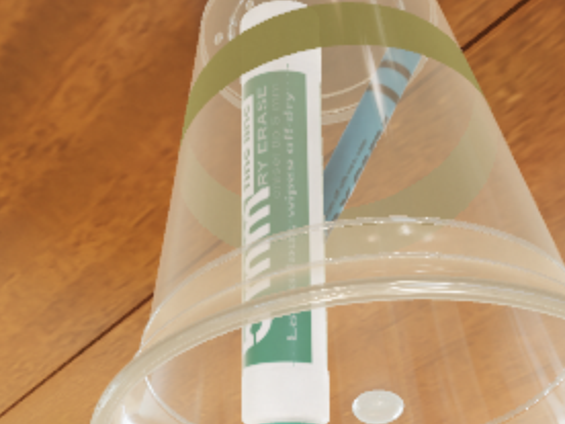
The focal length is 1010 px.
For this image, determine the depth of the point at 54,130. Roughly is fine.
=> 26 centimeters.
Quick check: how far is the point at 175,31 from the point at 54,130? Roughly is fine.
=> 4 centimeters.
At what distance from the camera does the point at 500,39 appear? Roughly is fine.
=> 25 centimeters.
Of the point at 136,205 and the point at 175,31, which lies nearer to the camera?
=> The point at 175,31.
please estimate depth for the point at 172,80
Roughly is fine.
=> 25 centimeters.
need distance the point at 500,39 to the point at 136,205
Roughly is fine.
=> 11 centimeters.
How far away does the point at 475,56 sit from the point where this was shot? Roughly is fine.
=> 25 centimeters.
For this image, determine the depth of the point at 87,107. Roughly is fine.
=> 26 centimeters.
